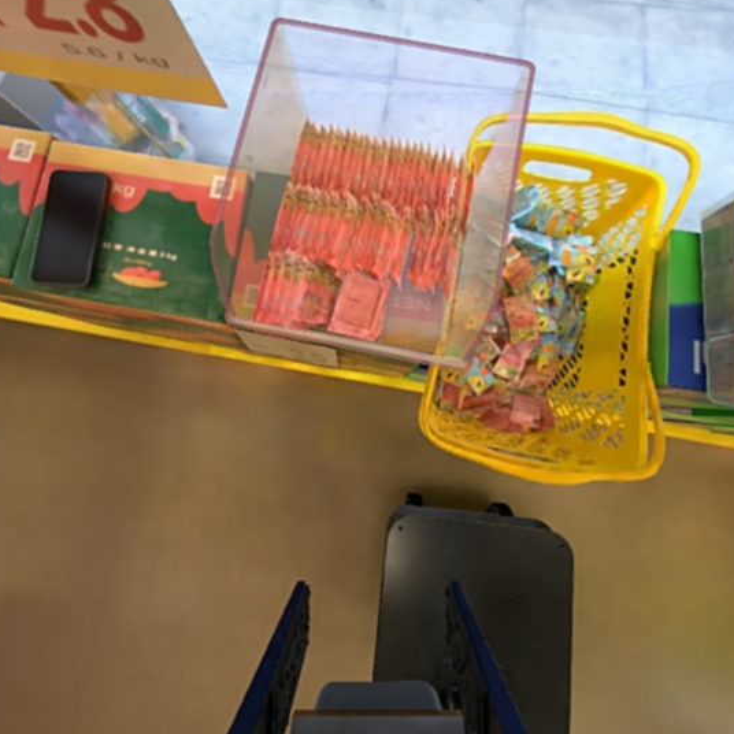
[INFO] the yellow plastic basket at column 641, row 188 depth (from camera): 469 millimeters.
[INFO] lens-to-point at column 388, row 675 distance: 901 millimeters.
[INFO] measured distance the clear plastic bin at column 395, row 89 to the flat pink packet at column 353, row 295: 221 millimeters.
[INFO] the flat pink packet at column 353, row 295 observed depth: 391 millimeters.
